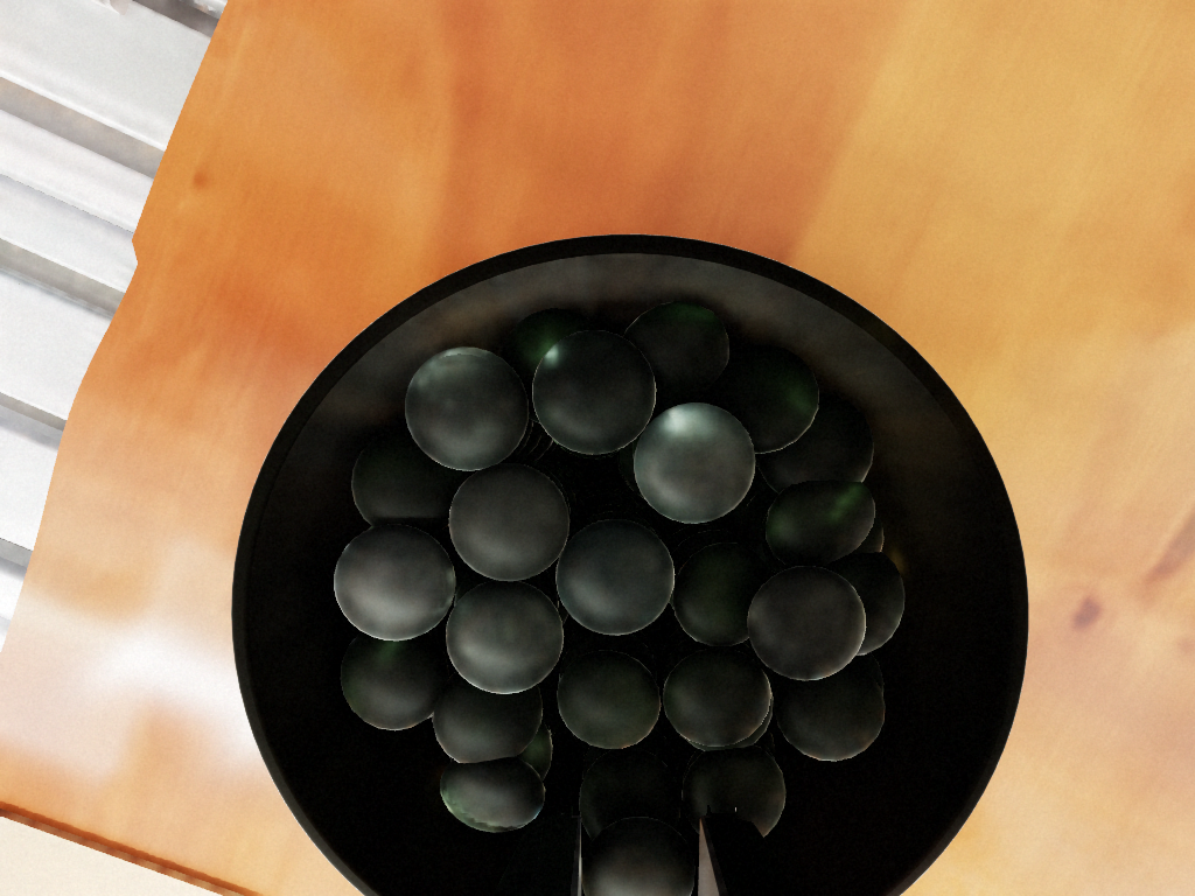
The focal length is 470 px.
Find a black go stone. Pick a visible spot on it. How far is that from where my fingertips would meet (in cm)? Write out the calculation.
Where the fingertips would meet: pixel (638, 839), depth ~ 8.8 cm
Black go stone: pixel (489, 525), depth ~ 7.8 cm
Ahead = object depth - fingertip depth = 7.8 - 8.8 = -1.0 cm
Right of the fingertips ~ -2.5 cm
Down from the fingertips ~ -6.1 cm
Straight-line distance = sqrt(ahead**2 + right**2 + down**2) = sqrt((-1.0)**2 + (-2.5)**2 + (-6.1)**2) = 6.7 cm
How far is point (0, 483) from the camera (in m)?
0.13
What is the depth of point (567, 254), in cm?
6.9
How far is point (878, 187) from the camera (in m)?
0.13
